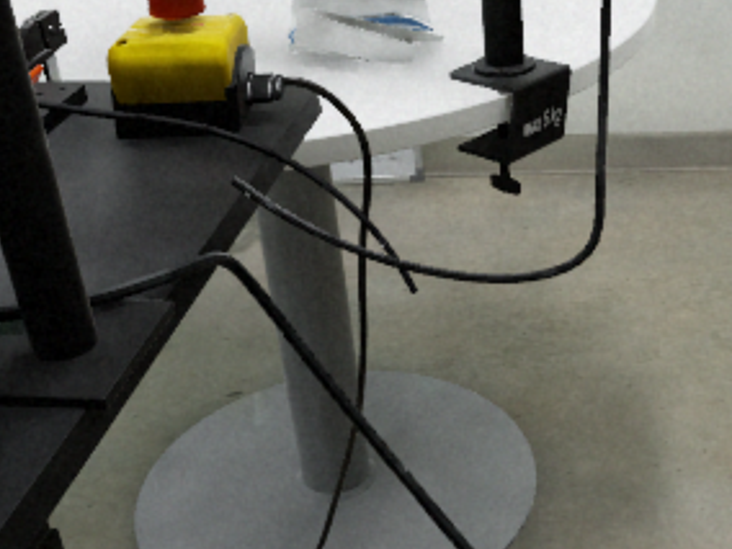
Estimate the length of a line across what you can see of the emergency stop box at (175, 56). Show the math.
Real size ≈ 9.9 cm
Edge pixels: (112, 103), (234, 13)
Apparent size = √((234 - 112)² + (103 - 13)²) = 152 px
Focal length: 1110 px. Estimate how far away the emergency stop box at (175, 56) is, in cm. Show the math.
Distance = focal length · real size / apparent size = 1110 · 9.9 / 152 = 72.3 cm
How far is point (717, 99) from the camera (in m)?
2.482
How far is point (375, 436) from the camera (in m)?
0.607
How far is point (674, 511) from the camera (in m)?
1.554
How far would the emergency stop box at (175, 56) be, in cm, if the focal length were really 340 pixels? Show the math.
Distance = focal length · real size / apparent size = 340 · 9.9 / 152 = 22.1 cm
